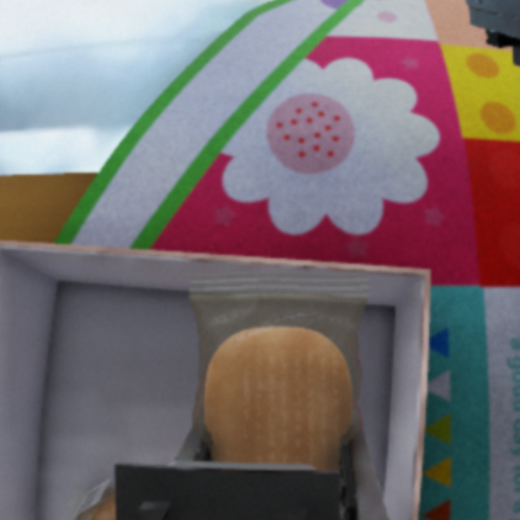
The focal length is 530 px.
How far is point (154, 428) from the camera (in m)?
0.248
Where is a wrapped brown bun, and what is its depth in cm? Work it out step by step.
Pixel: (307, 381)
Endpoints: (198, 372), (361, 372)
Apparent span = 361 - 198 = 163 px
Physical span ≈ 5.0 cm
Depth = focal length * physical span / apparent span = 530 * 5.0 / 163 = 16.3 cm
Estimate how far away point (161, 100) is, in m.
0.301
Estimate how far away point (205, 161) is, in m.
0.286
